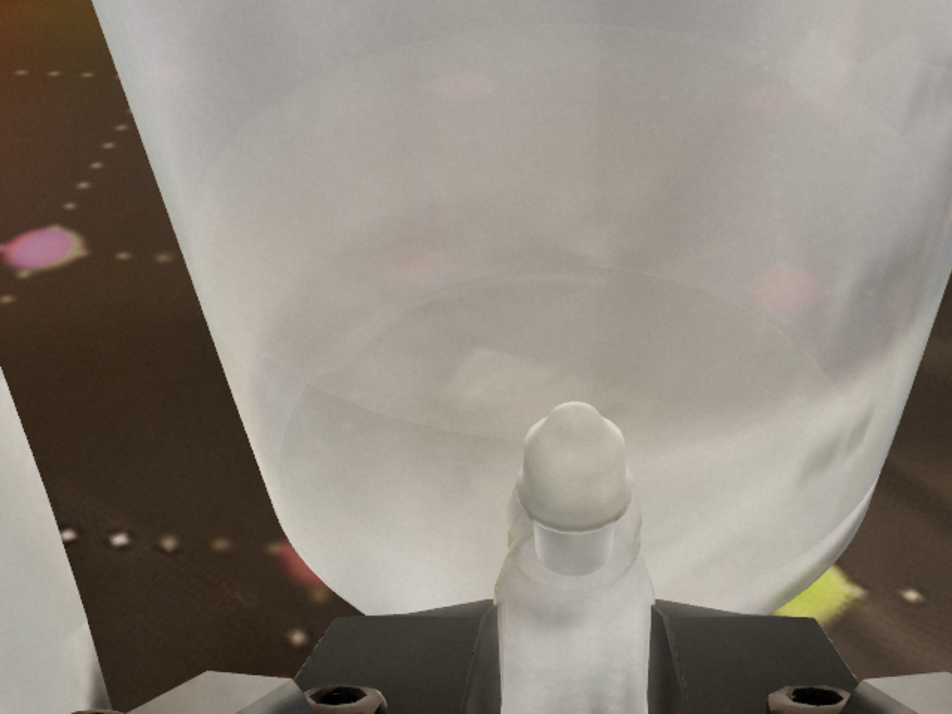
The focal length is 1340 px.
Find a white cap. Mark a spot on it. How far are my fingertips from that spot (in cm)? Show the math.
Where the fingertips would meet: pixel (574, 626), depth: about 14.3 cm
White cap: pixel (587, 458), depth: about 11.3 cm
Forward = object depth - fingertip depth = 11.3 - 14.3 = -3.0 cm
Right of the fingertips: about 0.1 cm
Down from the fingertips: about -2.0 cm
Distance = sqrt(forward^2 + right^2 + down^2) = sqrt((-3.0)^2 + 0.1^2 + (-2.0)^2) = 3.6 cm
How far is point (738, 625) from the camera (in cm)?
10.6
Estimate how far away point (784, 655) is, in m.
0.10
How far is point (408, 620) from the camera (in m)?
0.11
